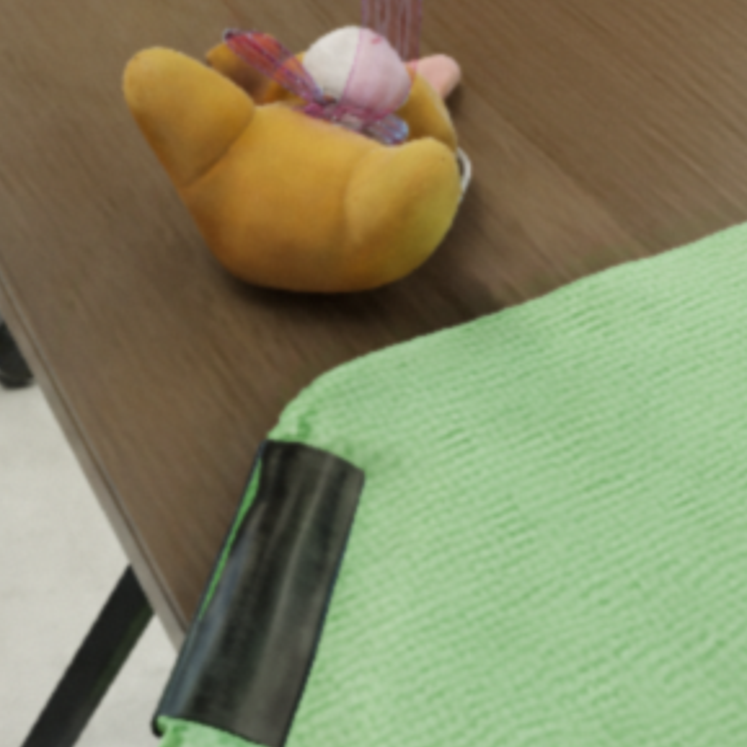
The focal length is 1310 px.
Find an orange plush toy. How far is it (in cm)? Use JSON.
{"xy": [319, 200], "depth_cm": 21.5}
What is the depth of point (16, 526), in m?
1.109
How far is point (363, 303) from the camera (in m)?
0.232
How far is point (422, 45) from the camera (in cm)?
29.2
